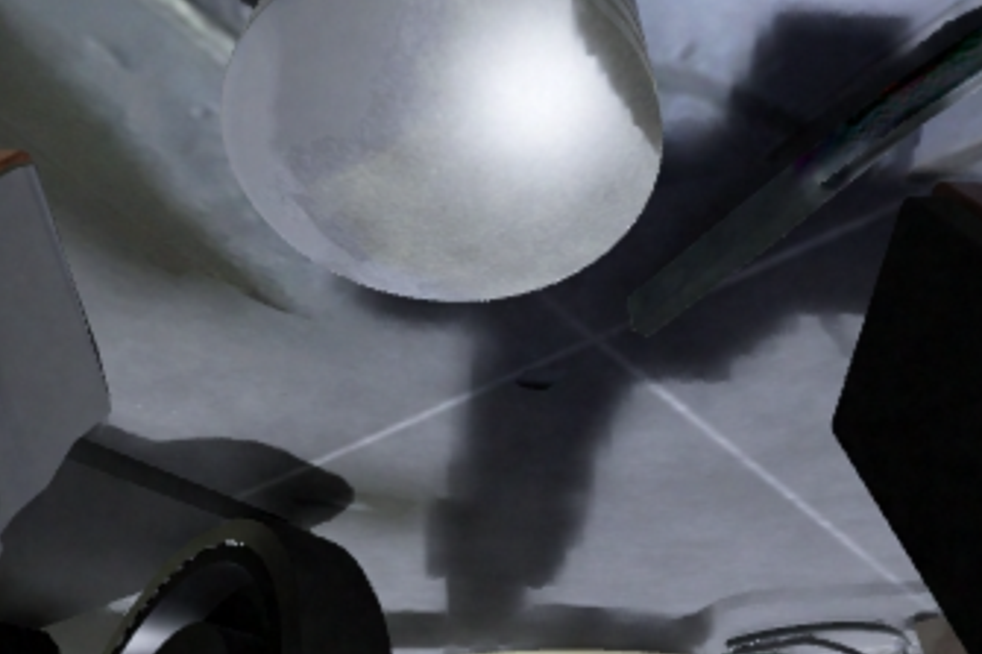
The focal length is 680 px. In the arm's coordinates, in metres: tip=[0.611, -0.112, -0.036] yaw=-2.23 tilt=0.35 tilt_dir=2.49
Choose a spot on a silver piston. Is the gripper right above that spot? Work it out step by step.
Silver piston: at (438, 95)
Spot straight below the gripper: (481, 144)
Gap right in the image ≈ -0.005 m
Gap up in the image ≈ 0.006 m
Image right, in the arm's axes = (cos(yaw), sin(yaw)) = (cos(-2.23), sin(-2.23)) = (-0.612, -0.790)
Image up, in the arm's axes = (-sin(yaw), cos(yaw)) = (0.790, -0.612)
Move = gap right · image right + gap up · image up = -0.005 · (-0.612, -0.790) + 0.006 · (0.790, -0.612) = (0.008, 0.000) m
Goal = tip + move = (0.611, -0.112) + (0.008, 0.000) = (0.619, -0.112) m
Length of the move = √(0.008² + 0.000²) = 0.008 m
Lined up (within 0.02 m)? 0.008 < 0.02, so yes
